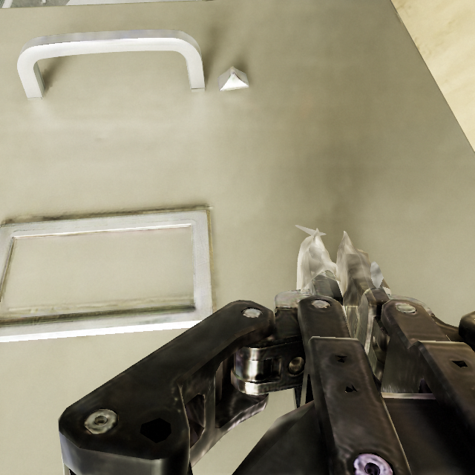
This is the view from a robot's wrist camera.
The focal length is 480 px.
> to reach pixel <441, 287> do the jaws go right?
Yes.
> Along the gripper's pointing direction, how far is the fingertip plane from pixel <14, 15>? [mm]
172mm in the pointing direction.
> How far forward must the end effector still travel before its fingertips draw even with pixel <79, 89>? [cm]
11.0cm.
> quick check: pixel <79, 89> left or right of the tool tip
Should be left.
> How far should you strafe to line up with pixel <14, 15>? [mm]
176mm to the left or so.
